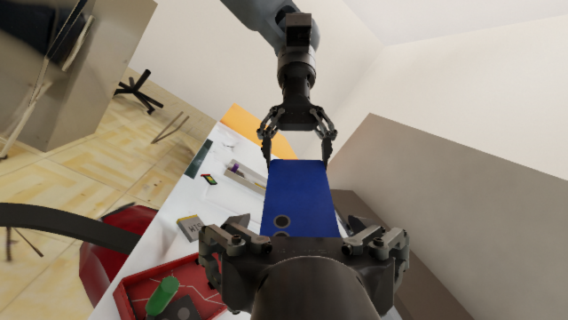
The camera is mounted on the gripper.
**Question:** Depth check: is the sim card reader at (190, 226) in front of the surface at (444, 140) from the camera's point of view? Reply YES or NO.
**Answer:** YES.

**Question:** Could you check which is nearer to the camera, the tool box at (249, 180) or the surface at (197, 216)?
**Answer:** The surface at (197, 216) sits closer.

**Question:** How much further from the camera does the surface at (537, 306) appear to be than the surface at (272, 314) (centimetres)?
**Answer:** Something like 29.9 cm.

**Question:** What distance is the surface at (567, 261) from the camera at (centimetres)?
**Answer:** It's 35.8 cm away.

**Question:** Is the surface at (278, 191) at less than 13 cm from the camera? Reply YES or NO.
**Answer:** NO.

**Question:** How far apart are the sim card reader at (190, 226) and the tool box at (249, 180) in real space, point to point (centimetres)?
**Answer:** I'd say 30.6 cm.

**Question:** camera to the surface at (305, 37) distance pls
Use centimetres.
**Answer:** Somewhere near 36.9 cm.

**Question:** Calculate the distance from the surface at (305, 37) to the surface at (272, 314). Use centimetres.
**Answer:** roughly 40.6 cm

